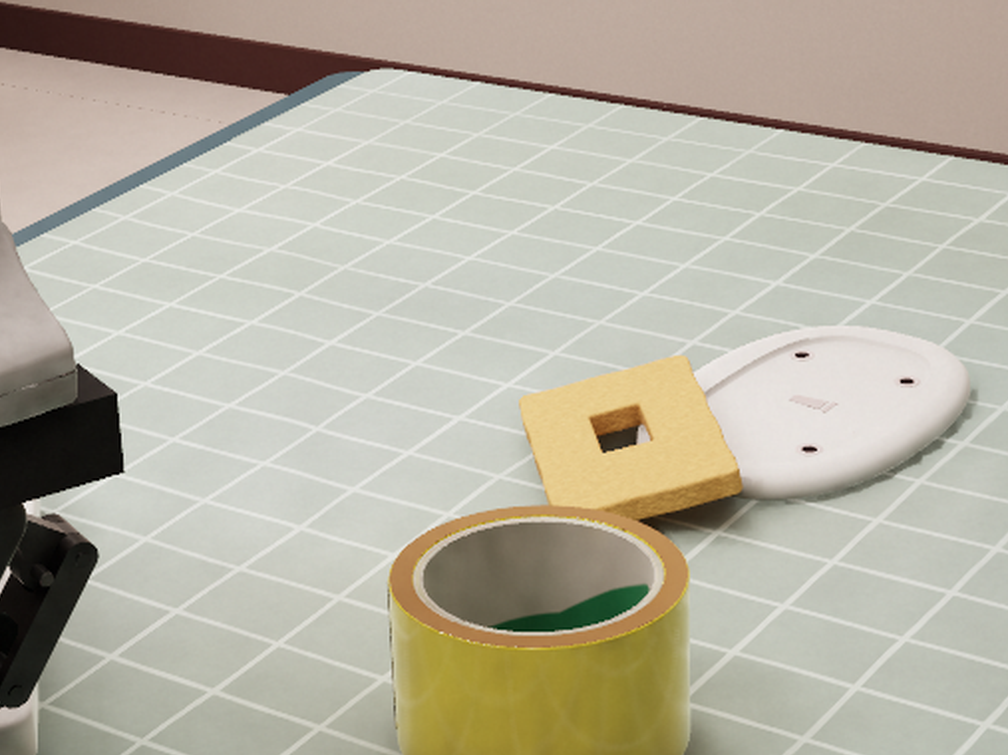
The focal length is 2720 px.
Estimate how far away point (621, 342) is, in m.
1.217
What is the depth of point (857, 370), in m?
1.156
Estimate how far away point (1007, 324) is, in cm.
120.5
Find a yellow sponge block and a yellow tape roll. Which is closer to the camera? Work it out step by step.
Yellow sponge block: at (657, 485), depth ≈ 104.7 cm
Yellow tape roll: at (563, 604), depth ≈ 94.9 cm
Comparison: 94.9 < 104.7
Closer: yellow tape roll
